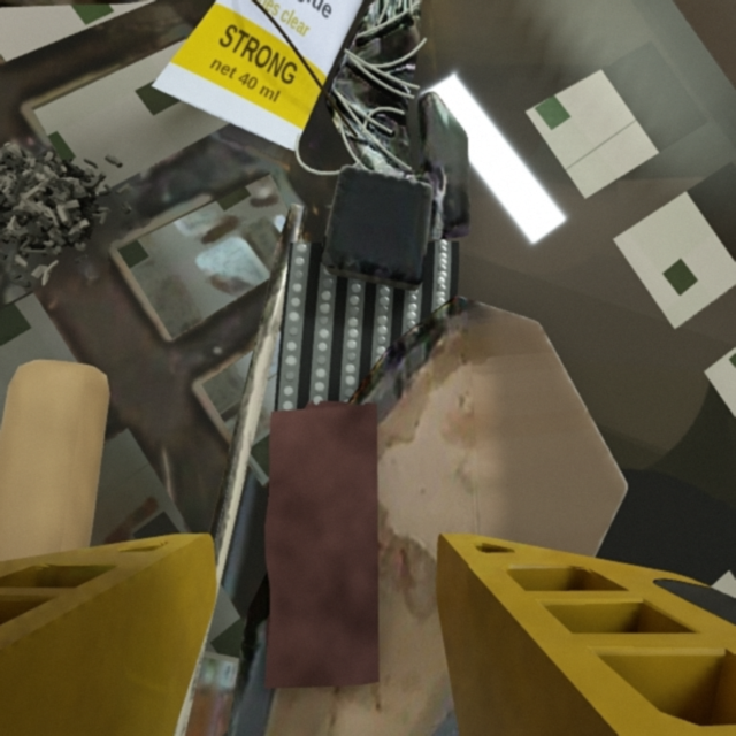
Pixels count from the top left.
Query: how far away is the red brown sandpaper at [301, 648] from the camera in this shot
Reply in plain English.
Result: It's about 12.2 centimetres away.
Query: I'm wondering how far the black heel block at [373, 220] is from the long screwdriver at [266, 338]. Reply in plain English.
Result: I get 4.6 centimetres.
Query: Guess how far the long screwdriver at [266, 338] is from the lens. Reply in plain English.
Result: I'd estimate 14.0 centimetres.
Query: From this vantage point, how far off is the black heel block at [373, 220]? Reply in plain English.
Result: The depth is 13.2 centimetres.
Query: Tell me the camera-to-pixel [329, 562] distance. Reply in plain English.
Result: It's about 12.6 centimetres away.
